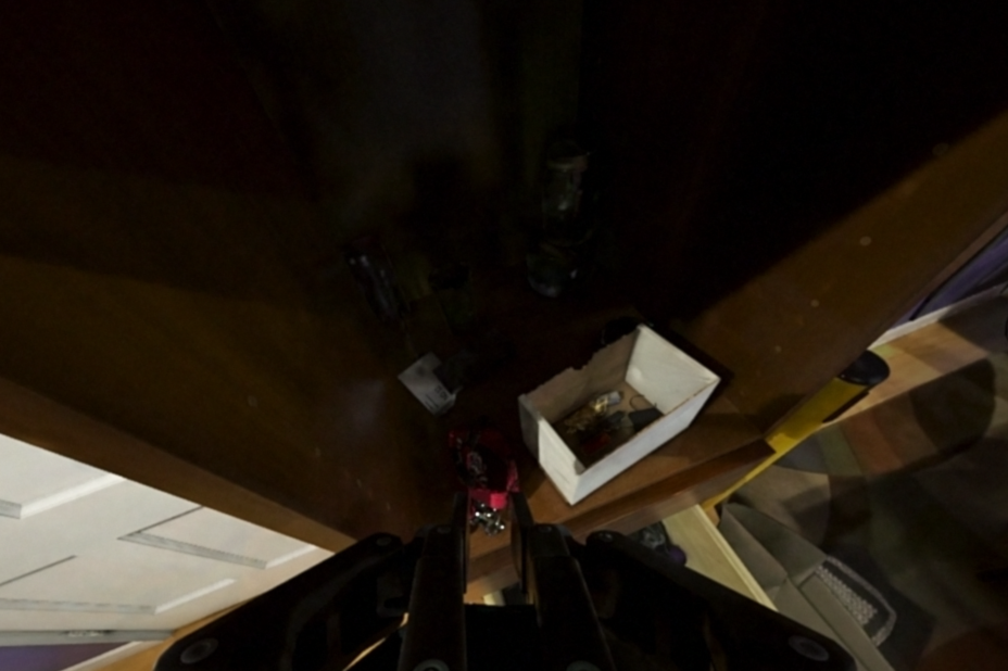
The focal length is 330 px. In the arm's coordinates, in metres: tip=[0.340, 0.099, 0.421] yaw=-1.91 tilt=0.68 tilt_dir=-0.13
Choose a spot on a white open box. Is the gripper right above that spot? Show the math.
White open box: pixel (570, 389)
Where the gripper would land: (531, 592)
Offset right in the image ≈ 0.065 m
Offset up in the image ≈ 0.146 m
Image right, in the arm's axes = (cos(yaw), sin(yaw)) = (cos(-1.91), sin(-1.91)) = (-0.333, -0.943)
Image up, in the arm's axes = (-sin(yaw), cos(yaw)) = (0.943, -0.333)
Move = offset right × image right + offset up × image up = 0.065 × (-0.333, -0.943) + 0.146 × (0.943, -0.333) = (0.116, -0.110) m
New position = tip + move = (0.340, 0.099) + (0.116, -0.110) = (0.456, -0.011) m
Length of the move = √(0.116² + (-0.110)²) = 0.160 m
Lined up (within 0.02 m)? 0.160 ≥ 0.02, so no
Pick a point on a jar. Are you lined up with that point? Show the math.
Jar: pixel (564, 162)
Where the gripper would land: (531, 592)
Offset right in the image ≈ 0.086 m
Offset up in the image ≈ 0.366 m
Image right, in the arm's axes = (cos(yaw), sin(yaw)) = (cos(-1.91), sin(-1.91)) = (-0.333, -0.943)
Image up, in the arm's axes = (-sin(yaw), cos(yaw)) = (0.943, -0.333)
Move = offset right × image right + offset up × image up = 0.086 × (-0.333, -0.943) + 0.366 × (0.943, -0.333) = (0.317, -0.203) m
New position = tip + move = (0.340, 0.099) + (0.317, -0.203) = (0.657, -0.104) m
Length of the move = √(0.317² + (-0.203)²) = 0.376 m
Lined up (within 0.02 m)? 0.376 ≥ 0.02, so no
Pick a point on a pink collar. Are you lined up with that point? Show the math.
Pink collar: pixel (462, 438)
Where the gripper would land: (531, 592)
Offset right in the image ≈ -0.049 m
Offset up in the image ≈ 0.116 m
Image right, in the arm's axes = (cos(yaw), sin(yaw)) = (cos(-1.91), sin(-1.91)) = (-0.333, -0.943)
Image up, in the arm's axes = (-sin(yaw), cos(yaw)) = (0.943, -0.333)
Move = offset right × image right + offset up × image up = -0.049 × (-0.333, -0.943) + 0.116 × (0.943, -0.333) = (0.126, 0.008) m
New position = tip + move = (0.340, 0.099) + (0.126, 0.008) = (0.466, 0.107) m
Length of the move = √(0.126² + 0.008²) = 0.126 m
Lined up (within 0.02 m)? 0.126 ≥ 0.02, so no
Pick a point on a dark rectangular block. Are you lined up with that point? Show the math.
Dark rectangular block: pixel (490, 345)
Where the gripper would land: (531, 592)
Offset right in the image ≈ -0.020 m
Offset up in the image ≈ 0.251 m
Image right, in the arm's axes = (cos(yaw), sin(yaw)) = (cos(-1.91), sin(-1.91)) = (-0.333, -0.943)
Image up, in the arm's axes = (-sin(yaw), cos(yaw)) = (0.943, -0.333)
Move = offset right × image right + offset up × image up = -0.020 × (-0.333, -0.943) + 0.251 × (0.943, -0.333) = (0.243, -0.065) m
New position = tip + move = (0.340, 0.099) + (0.243, -0.065) = (0.583, 0.034) m
Length of the move = √(0.243² + (-0.065)²) = 0.252 m
Lined up (within 0.02 m)? 0.252 ≥ 0.02, so no
